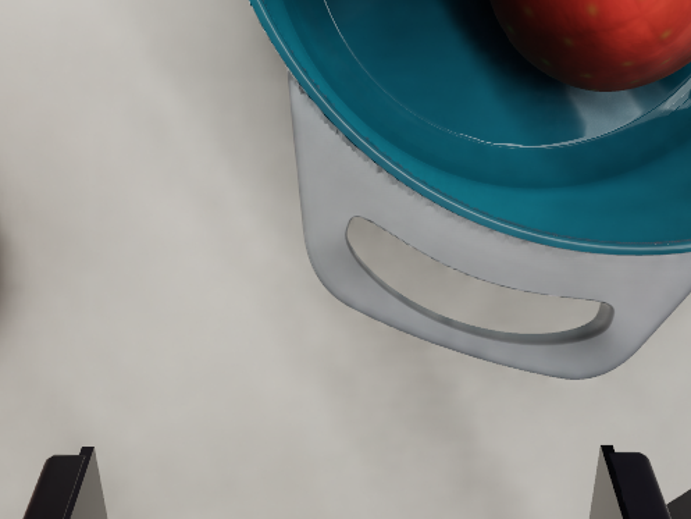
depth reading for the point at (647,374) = 22.7 cm
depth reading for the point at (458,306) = 22.4 cm
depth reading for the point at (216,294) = 22.2 cm
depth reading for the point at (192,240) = 22.1 cm
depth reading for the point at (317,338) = 22.4 cm
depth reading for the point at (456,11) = 21.4 cm
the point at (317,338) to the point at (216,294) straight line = 2.3 cm
